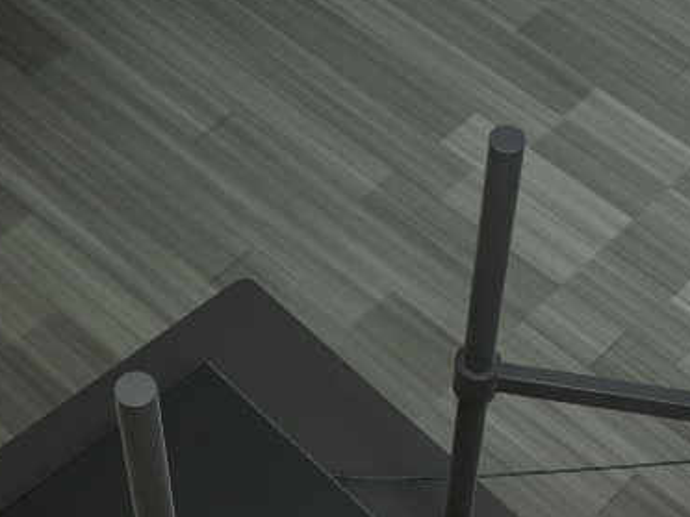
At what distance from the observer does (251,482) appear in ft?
6.823

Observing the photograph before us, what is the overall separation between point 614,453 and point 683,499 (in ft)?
0.516

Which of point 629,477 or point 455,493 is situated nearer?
point 455,493

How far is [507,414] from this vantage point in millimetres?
3271

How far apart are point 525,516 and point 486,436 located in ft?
0.607

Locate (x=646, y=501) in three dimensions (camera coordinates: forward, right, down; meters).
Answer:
(3.155, 0.566, 0.456)

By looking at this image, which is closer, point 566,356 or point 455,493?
point 455,493

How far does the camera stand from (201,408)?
2144mm

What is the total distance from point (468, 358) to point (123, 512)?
55.5cm

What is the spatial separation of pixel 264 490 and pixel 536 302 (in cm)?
146.1

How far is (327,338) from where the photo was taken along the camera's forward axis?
3377mm

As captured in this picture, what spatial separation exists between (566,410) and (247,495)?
4.357 ft

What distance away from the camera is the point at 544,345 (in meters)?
3.372

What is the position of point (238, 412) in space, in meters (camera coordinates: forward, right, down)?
(2.142, -0.134, 0.194)

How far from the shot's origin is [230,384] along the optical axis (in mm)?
2168

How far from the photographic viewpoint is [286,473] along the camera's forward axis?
2.089 m

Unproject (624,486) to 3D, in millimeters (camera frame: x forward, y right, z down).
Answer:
(3174, 527, 431)

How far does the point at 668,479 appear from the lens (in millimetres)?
3185

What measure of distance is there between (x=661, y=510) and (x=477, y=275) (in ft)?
5.474

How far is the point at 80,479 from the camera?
2079mm
